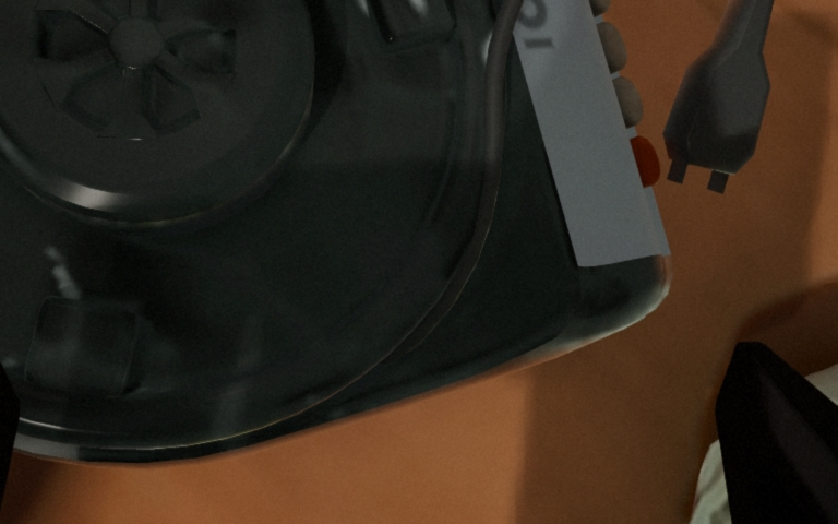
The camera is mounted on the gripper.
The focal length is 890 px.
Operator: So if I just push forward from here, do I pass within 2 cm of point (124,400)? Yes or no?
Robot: No
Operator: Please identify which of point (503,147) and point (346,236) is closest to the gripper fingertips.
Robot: Point (346,236)
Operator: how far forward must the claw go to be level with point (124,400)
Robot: 1.8 cm
